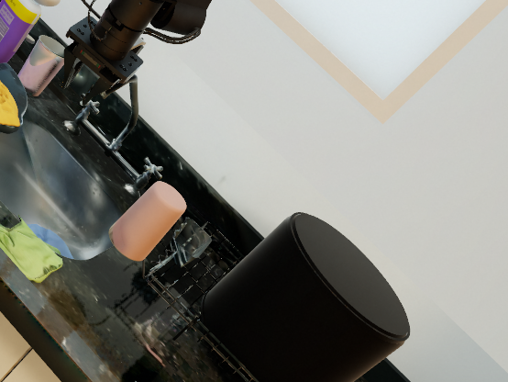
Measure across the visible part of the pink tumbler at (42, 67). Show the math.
Actual span: about 6.9 cm
Edges: (27, 58), (55, 74)
Span in pixels = sqrt((55 - 27)^2 + (74 - 58)^2) = 32 px
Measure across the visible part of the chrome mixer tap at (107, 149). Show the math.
Actual span: about 22.5 cm
Edges: (75, 116), (143, 188)
Span in pixels = sqrt((143 - 75)^2 + (188 - 116)^2) = 99 px
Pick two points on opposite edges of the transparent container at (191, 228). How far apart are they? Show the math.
Actual span: about 6.7 cm
Edges: (174, 233), (200, 255)
Span in pixels = sqrt((200 - 174)^2 + (255 - 233)^2) = 34 px
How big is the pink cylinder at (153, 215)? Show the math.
Actual span: about 13.5 cm
Edges: (119, 252), (177, 191)
Span in pixels = sqrt((177 - 119)^2 + (252 - 191)^2) = 84 px
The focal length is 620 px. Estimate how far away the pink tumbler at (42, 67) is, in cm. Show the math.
Distance = focal length * actual span / span in pixels = 620 * 6.9 / 32 = 133.7 cm
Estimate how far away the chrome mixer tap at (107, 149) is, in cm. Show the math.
Distance = focal length * actual span / span in pixels = 620 * 22.5 / 99 = 140.9 cm
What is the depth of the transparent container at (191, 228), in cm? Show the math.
Distance = focal length * actual span / span in pixels = 620 * 6.7 / 34 = 122.2 cm
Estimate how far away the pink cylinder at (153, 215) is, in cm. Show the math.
Distance = focal length * actual span / span in pixels = 620 * 13.5 / 84 = 99.6 cm
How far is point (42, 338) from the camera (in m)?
0.879
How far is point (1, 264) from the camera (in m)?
0.911
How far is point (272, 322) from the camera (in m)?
1.029
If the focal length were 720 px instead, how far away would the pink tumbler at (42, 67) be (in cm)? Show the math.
Distance = focal length * actual span / span in pixels = 720 * 6.9 / 32 = 155.2 cm
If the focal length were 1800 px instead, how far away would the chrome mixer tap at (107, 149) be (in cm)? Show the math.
Distance = focal length * actual span / span in pixels = 1800 * 22.5 / 99 = 409.1 cm
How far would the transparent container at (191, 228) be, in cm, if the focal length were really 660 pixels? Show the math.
Distance = focal length * actual span / span in pixels = 660 * 6.7 / 34 = 130.1 cm
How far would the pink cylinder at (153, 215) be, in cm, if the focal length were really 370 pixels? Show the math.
Distance = focal length * actual span / span in pixels = 370 * 13.5 / 84 = 59.5 cm
